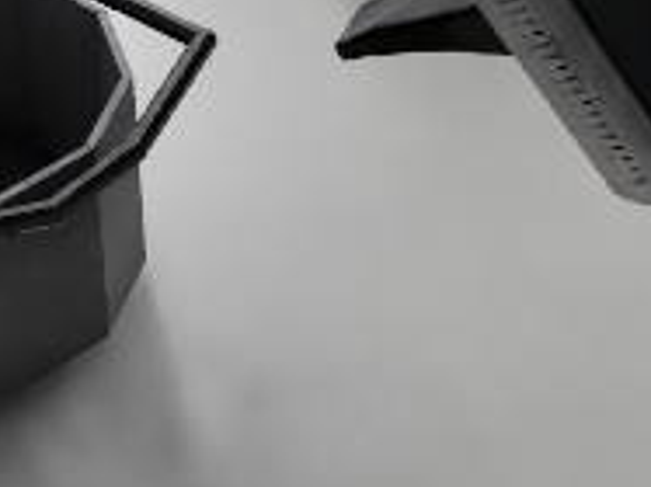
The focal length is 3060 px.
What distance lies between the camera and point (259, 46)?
890mm

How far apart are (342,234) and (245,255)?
0.027m

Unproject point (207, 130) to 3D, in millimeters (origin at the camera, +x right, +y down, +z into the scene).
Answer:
(-33, -32, 857)

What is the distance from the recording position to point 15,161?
0.839m

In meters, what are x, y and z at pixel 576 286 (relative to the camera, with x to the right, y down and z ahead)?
(0.065, 0.011, 0.798)

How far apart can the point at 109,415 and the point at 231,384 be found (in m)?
0.032

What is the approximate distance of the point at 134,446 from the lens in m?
0.752

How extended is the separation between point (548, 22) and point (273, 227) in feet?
0.736

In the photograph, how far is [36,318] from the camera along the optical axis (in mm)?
759

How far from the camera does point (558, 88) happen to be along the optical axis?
623mm

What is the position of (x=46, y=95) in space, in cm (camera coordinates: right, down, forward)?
(-7.5, -4.0, 83.1)

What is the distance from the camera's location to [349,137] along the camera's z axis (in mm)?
853

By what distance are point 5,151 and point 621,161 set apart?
10.36 inches

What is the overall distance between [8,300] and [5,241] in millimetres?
18

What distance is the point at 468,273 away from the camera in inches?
31.63

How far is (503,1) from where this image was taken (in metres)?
0.614

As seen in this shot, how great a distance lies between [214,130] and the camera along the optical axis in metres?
0.857
